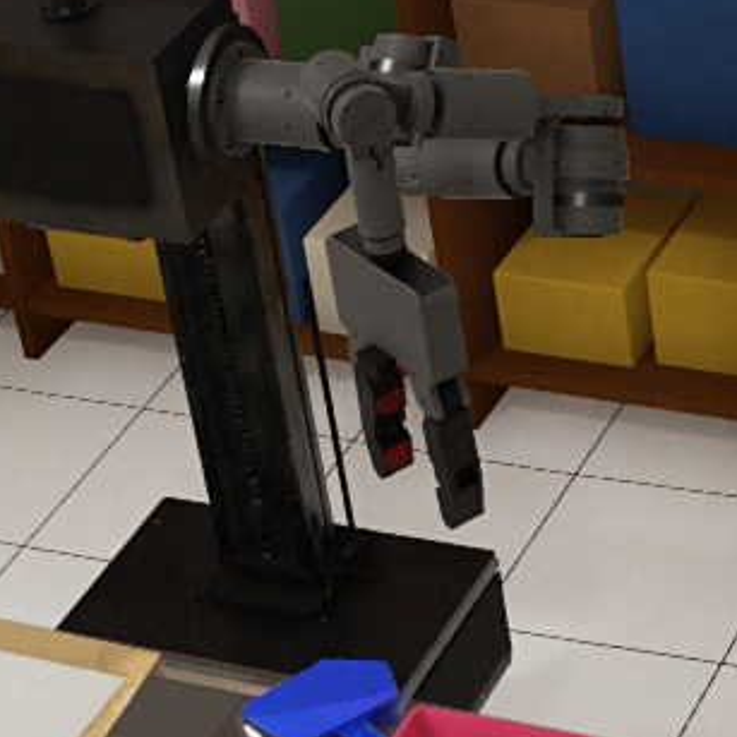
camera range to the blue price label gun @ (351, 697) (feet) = 11
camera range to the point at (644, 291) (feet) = 17
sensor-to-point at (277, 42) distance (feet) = 17
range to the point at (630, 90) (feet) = 16
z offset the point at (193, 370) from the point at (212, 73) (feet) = 2
